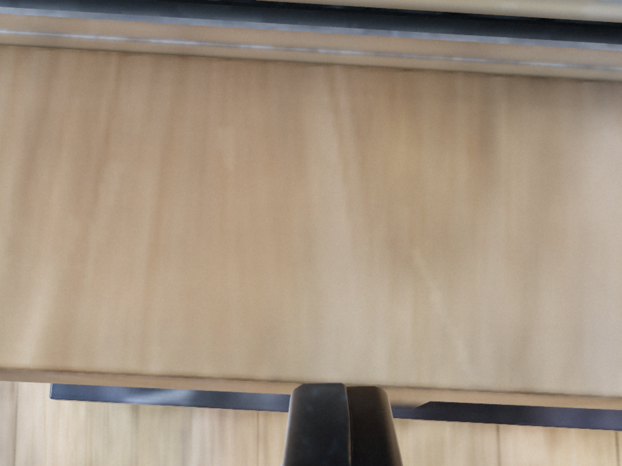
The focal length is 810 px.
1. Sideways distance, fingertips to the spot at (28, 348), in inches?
left by 2.4 inches
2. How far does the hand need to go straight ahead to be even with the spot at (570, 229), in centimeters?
7.2 centimeters
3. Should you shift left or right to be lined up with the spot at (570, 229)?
right
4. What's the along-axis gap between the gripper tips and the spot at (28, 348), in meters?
0.058 meters
